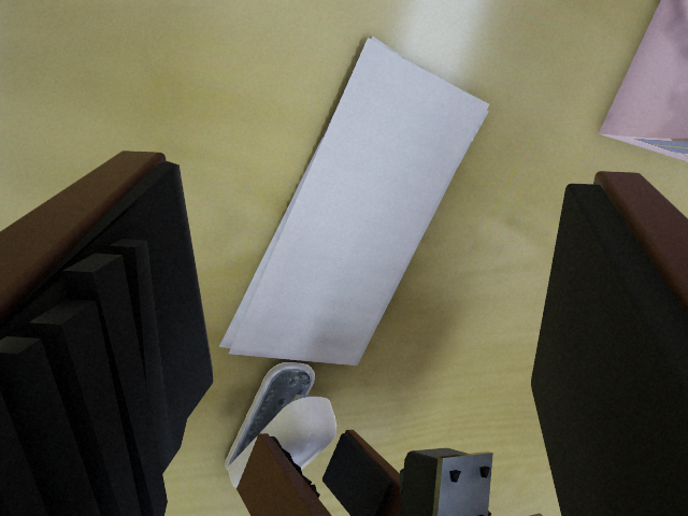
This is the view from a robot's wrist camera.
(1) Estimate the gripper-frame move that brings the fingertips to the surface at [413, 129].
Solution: 0.3 centimeters to the right / 4.2 centimeters down / 19.0 centimeters forward
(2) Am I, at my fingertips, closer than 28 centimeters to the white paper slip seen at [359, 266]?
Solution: yes
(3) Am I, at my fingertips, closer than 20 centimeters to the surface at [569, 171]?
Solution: no
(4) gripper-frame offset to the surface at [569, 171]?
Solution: 8.5 centimeters to the right / 8.4 centimeters down / 25.6 centimeters forward
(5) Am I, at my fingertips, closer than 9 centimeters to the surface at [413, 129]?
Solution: no
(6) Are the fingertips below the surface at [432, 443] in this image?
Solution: no
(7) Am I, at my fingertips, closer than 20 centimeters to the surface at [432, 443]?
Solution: no
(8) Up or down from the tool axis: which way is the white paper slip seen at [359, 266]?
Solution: down
